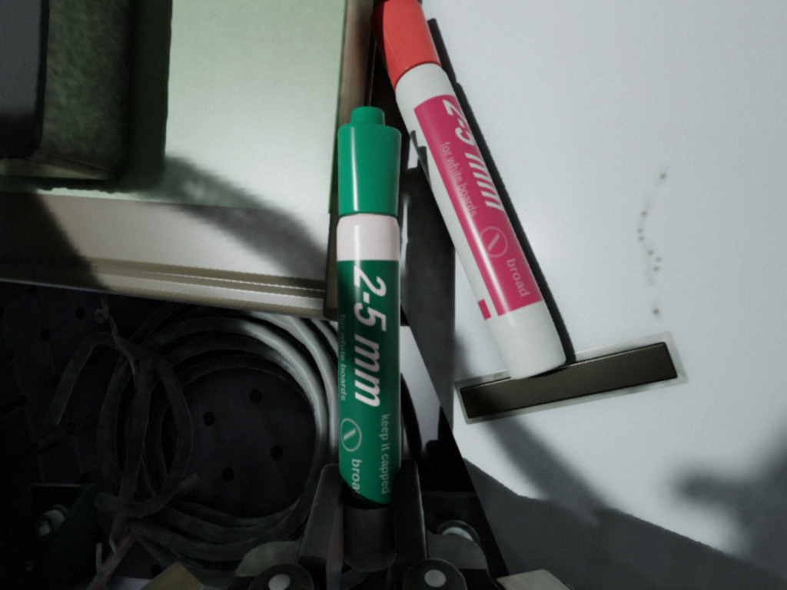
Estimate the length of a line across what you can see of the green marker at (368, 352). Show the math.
True span ≈ 9.3 cm
Edge pixels: (367, 213), (370, 571)
Span in the image = √((370 - 367)² + (571 - 213)²) = 358 px
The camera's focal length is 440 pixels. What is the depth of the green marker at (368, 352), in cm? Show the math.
Distance = focal length · true span / span in the image = 440 · 9.3 / 358 = 11.4 cm
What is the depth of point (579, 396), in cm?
12.0
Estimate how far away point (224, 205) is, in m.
0.129
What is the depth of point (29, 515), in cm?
21.1
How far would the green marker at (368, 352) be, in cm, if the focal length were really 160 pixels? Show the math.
Distance = focal length · true span / span in the image = 160 · 9.3 / 358 = 4.2 cm
